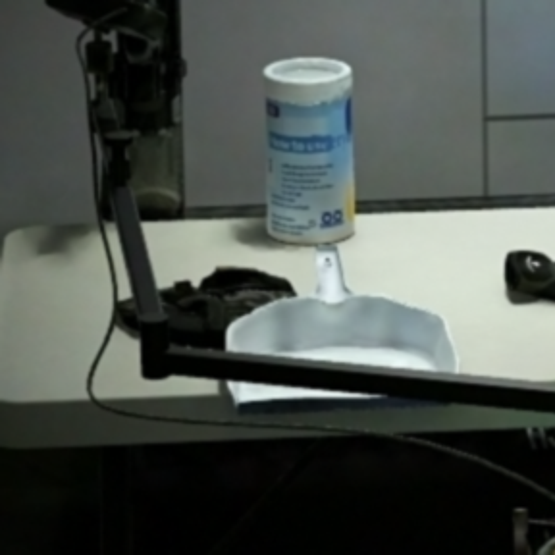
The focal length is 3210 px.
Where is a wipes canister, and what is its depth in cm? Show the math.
Location: (301, 139)
Edges: (266, 172), (352, 170)
Size in pixels = sqrt((352 - 266)**2 + (172 - 170)**2) = 86 px
True size ~ 10.6 cm
Depth = focal length * true size / size in pixels = 3210 * 10.6 / 86 = 395.7 cm
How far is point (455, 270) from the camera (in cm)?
385.4
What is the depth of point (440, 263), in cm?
388.1
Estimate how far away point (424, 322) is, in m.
3.576
